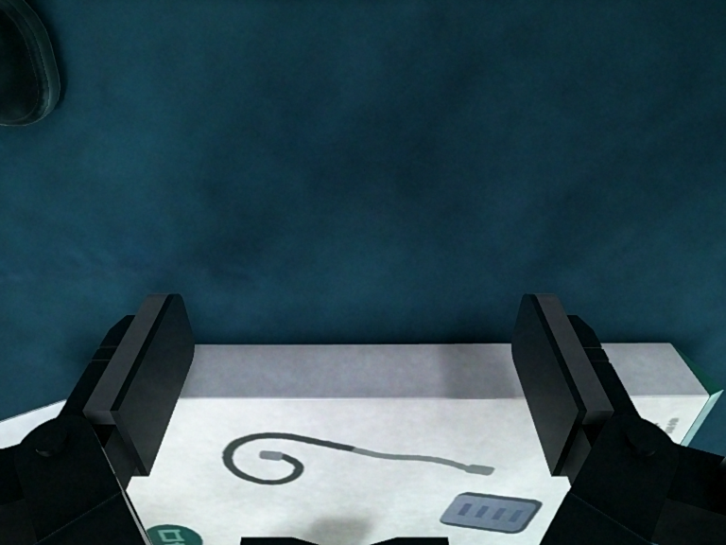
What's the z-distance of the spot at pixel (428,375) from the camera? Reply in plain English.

The depth is 151 millimetres.

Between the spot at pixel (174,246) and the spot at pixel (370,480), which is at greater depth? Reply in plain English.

The spot at pixel (370,480) is the farther one.

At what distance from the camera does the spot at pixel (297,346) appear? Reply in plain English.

Roughly 161 millimetres.

